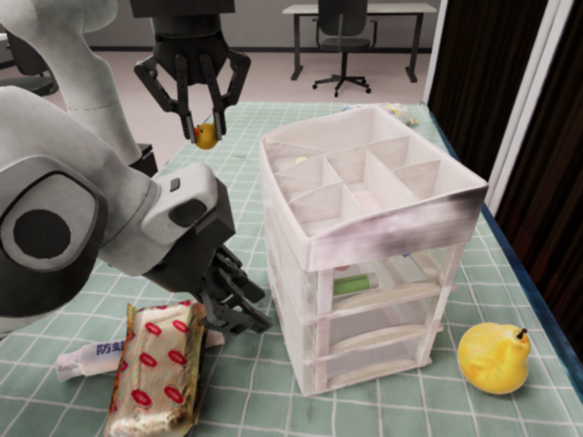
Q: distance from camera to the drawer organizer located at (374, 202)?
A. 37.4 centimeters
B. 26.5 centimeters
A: A
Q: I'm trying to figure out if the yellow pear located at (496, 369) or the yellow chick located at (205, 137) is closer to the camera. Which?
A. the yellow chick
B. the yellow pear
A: B
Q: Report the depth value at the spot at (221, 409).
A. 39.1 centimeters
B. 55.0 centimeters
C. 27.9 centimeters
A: A
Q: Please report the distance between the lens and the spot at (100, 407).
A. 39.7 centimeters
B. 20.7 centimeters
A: A
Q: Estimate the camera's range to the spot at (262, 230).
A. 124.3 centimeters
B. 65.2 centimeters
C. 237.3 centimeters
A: B
